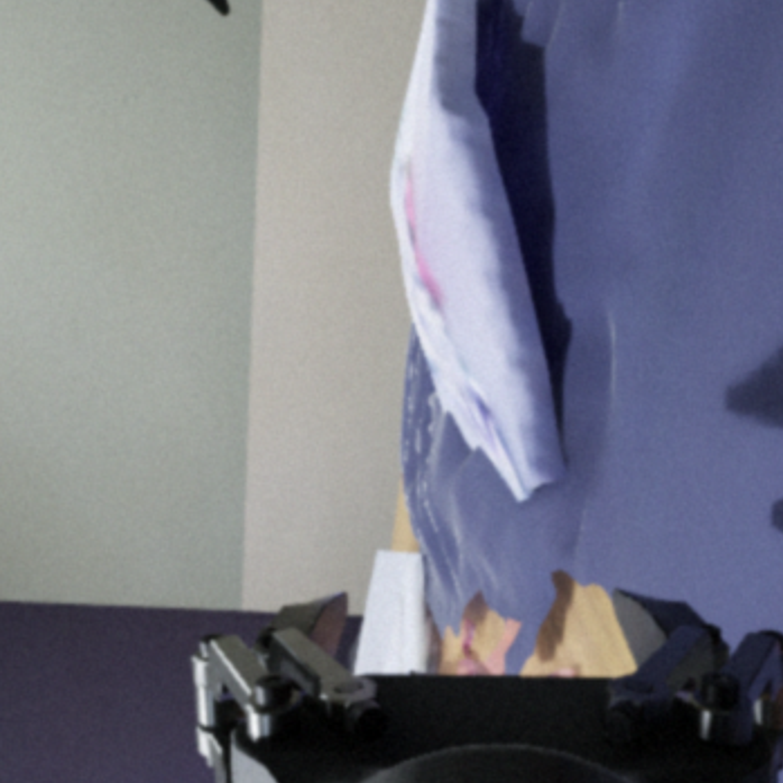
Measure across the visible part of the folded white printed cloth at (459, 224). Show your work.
Physical size ~ 31.7 cm
Opposite edges: (425, 13), (501, 477)
Size in the image = sqrt((501 - 425)**2 + (477 - 13)**2) = 470 px
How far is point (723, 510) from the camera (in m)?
0.272
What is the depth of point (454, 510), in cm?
53.5
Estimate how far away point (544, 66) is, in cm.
38.8
